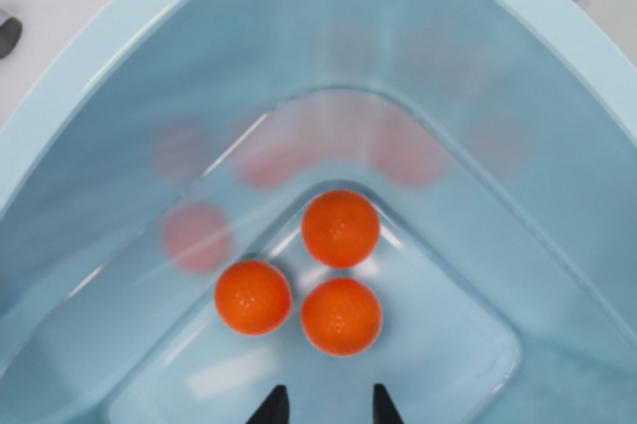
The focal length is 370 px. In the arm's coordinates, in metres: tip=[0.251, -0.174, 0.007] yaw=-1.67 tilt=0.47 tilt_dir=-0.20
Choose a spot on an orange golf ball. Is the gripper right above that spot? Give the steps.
Orange golf ball: at (324, 313)
Where the gripper would land: (331, 348)
Gap right in the picture: about -0.003 m
Gap up in the picture: about 0.019 m
Picture right, in the arm's axes = (cos(yaw), sin(yaw)) = (cos(-1.67), sin(-1.67)) = (-0.099, -0.995)
Picture up, in the arm's axes = (-sin(yaw), cos(yaw)) = (0.995, -0.099)
Move = gap right * picture right + gap up * picture up = -0.003 * (-0.099, -0.995) + 0.019 * (0.995, -0.099) = (0.019, 0.001) m
Goal = tip + move = (0.251, -0.174) + (0.019, 0.001) = (0.270, -0.173) m
Distance to move = sqrt(0.019^2 + 0.001^2) = 0.019 m
Lined up (within 0.02 m)? 0.019 < 0.02, so yes
